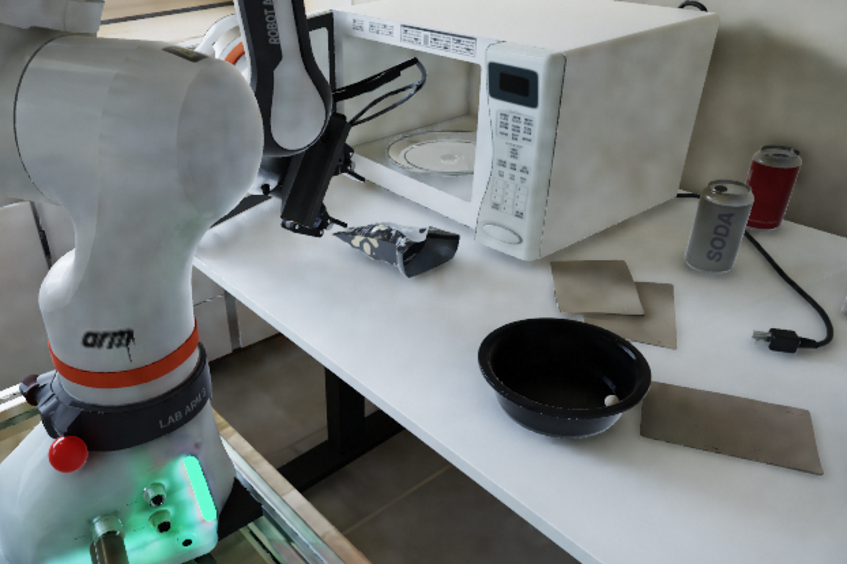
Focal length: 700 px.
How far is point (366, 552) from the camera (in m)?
1.547
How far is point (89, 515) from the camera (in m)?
0.536
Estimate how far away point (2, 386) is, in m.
1.713
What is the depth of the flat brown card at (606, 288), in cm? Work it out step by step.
Actual span ≈ 11.0 cm
Edge pixels: (554, 288), (635, 288)
Apparent span = 635 - 554 = 81 px
Distance = focal length × actual span / apparent span = 700 × 11.0 / 81 = 95.1 cm
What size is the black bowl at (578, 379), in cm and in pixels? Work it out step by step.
Actual span ≈ 17.3 cm
Edge pixels: (484, 378), (652, 378)
Apparent span = 652 - 484 = 168 px
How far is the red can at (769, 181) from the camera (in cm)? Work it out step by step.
Actual span ≈ 13.3 cm
Edge pixels: (753, 230), (782, 145)
Apparent span = √((782 - 753)² + (230 - 145)²) = 90 px
Distance = focal length × actual span / apparent span = 700 × 13.3 / 90 = 103.4 cm
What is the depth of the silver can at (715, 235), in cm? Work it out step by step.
Actual span ≈ 13.3 cm
Edge pixels: (704, 272), (732, 180)
Apparent span = √((732 - 704)² + (272 - 180)²) = 96 px
Distance = focal length × actual span / apparent span = 700 × 13.3 / 96 = 97.0 cm
